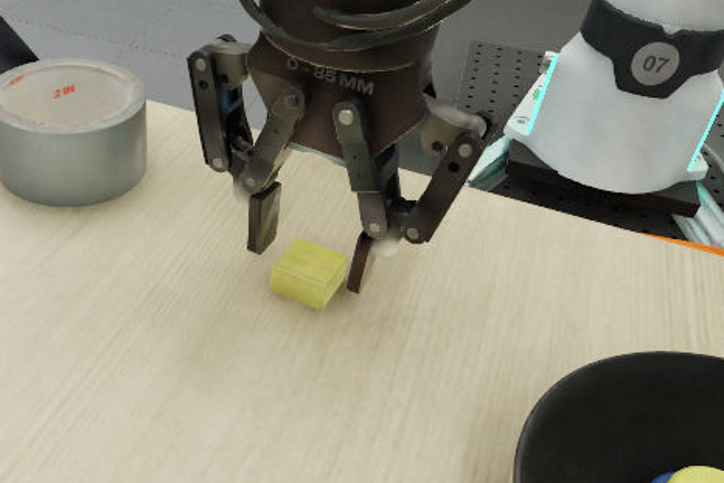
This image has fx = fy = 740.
A grasp on the yellow wooden block at (319, 269) requires a jaw opening of about 1.5 inches.
Going straight from the grey duct tape roll at (41, 114) to the yellow wooden block at (319, 269) covers 8.7 inches.
Checking the yellow wooden block at (319, 269) against the grey duct tape roll, the farther from the camera turns out to be the grey duct tape roll.
